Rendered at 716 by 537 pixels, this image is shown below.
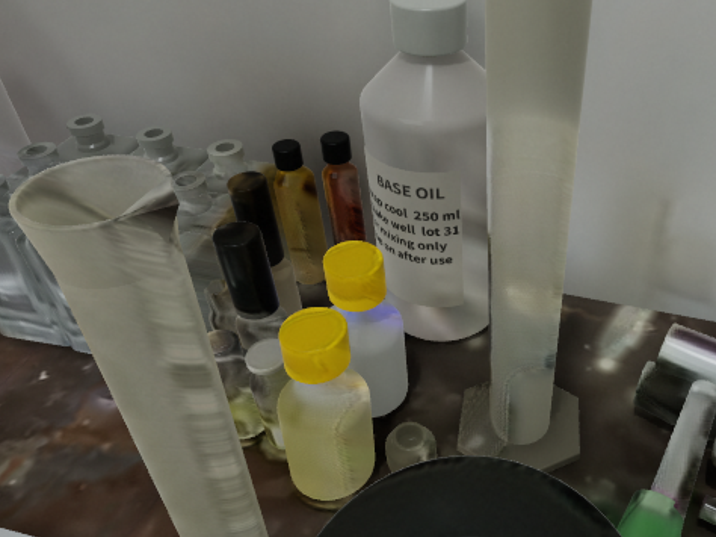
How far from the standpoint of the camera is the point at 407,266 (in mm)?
263

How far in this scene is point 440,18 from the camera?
0.211m

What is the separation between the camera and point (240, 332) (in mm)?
253

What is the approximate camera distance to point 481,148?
0.229 meters

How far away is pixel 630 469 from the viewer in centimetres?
22.5

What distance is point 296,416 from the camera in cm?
21.4

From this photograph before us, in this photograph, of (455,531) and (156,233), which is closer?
(455,531)

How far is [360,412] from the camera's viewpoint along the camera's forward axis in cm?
21.5

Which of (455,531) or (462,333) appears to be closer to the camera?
(455,531)

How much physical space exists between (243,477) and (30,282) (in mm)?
182

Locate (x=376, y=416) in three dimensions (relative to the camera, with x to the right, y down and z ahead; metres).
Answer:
(0.010, 0.058, 0.258)

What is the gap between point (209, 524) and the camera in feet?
0.482

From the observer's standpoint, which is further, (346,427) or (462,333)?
(462,333)

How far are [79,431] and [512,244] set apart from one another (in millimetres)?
192

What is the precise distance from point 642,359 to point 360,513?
0.747 ft

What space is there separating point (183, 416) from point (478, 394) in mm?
154

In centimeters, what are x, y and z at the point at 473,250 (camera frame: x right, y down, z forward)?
(4.8, -0.7, 25.6)

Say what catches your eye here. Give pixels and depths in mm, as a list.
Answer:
- translucent plastic measuring cylinder [156, 336]: 115 mm
